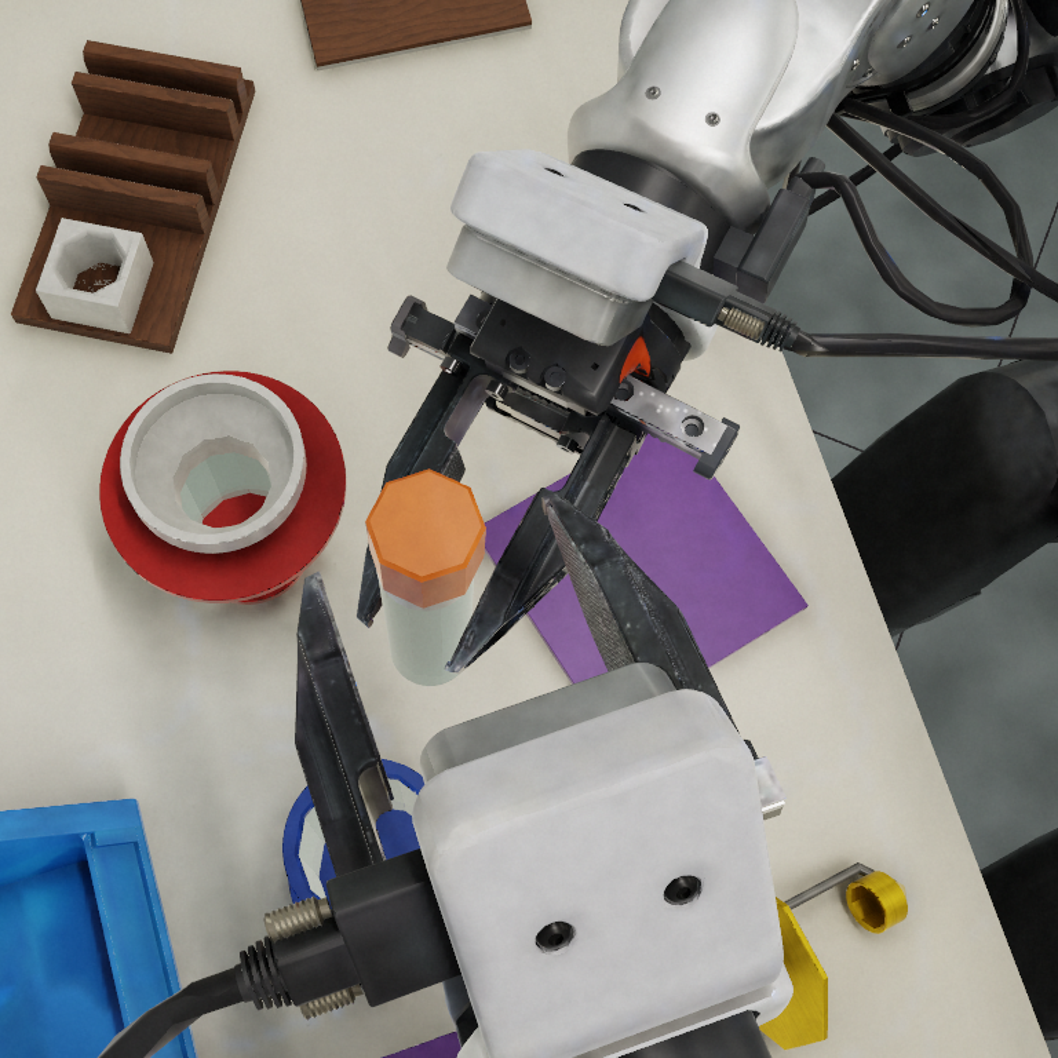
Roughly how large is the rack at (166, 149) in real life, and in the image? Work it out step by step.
True span ≈ 13.4 cm
Opposite edges: (82, 336), (171, 55)
Span in pixels = √((171 - 82)² + (336 - 55)²) = 295 px
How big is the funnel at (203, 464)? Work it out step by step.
True span ≈ 6.4 cm
Opposite edges: (120, 464), (305, 464)
Span in pixels = 305 - 120 = 185 px
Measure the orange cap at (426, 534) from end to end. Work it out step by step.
True span ≈ 3.1 cm
Opposite edges: (407, 476), (448, 600)
Span in pixels = √((448 - 407)² + (600 - 476)²) = 131 px
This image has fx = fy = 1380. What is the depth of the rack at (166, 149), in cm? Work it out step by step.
Depth = focal length · true span / span in pixels = 1380 · 13.4 / 295 = 62.7 cm
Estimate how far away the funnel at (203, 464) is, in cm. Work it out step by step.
Depth = focal length · true span / span in pixels = 1380 · 6.4 / 185 = 47.7 cm
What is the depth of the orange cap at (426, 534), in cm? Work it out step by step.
Depth = focal length · true span / span in pixels = 1380 · 3.1 / 131 = 32.7 cm
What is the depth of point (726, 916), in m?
0.205
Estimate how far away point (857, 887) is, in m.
0.514
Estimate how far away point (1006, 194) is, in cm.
40.3
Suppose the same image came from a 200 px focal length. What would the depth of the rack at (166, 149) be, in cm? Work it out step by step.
Depth = focal length · true span / span in pixels = 200 · 13.4 / 295 = 9.1 cm
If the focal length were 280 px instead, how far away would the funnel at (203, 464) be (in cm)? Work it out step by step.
Depth = focal length · true span / span in pixels = 280 · 6.4 / 185 = 9.7 cm
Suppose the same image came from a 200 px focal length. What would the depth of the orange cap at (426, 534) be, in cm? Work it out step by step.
Depth = focal length · true span / span in pixels = 200 · 3.1 / 131 = 4.7 cm
